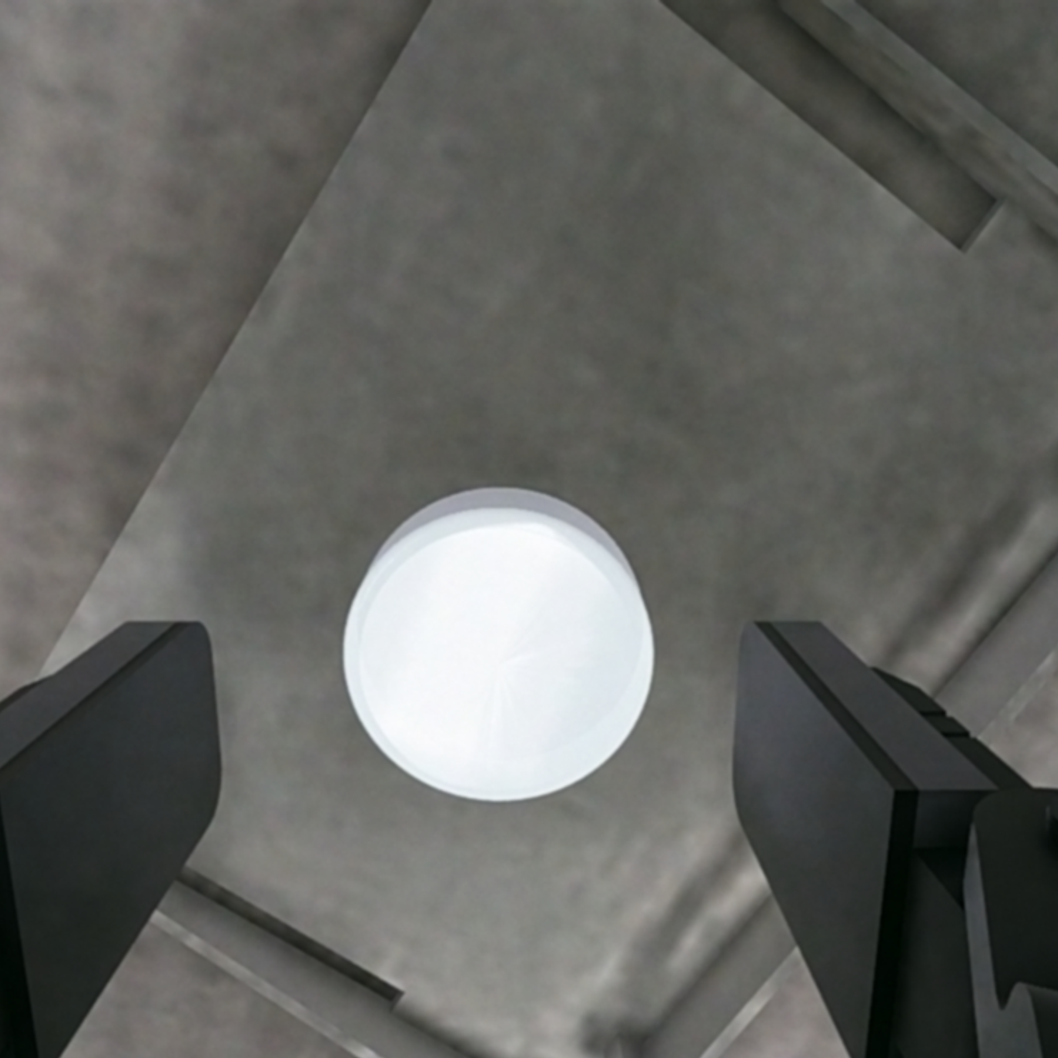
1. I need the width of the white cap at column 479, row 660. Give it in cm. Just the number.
3.6
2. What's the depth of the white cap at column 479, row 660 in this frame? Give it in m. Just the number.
0.105
